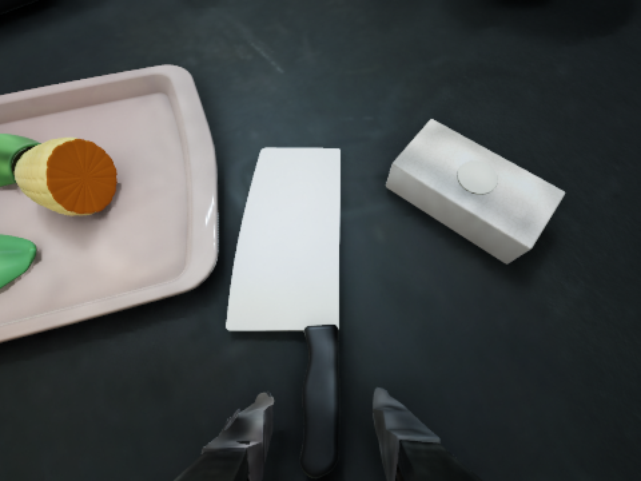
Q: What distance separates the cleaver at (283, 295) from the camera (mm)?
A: 151 mm
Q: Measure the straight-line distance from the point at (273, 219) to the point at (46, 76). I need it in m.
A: 0.20 m
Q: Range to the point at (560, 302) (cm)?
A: 15 cm
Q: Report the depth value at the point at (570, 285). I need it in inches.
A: 6 in
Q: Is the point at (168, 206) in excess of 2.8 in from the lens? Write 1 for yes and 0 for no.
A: 1
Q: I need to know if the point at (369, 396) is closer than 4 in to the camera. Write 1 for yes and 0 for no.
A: 0
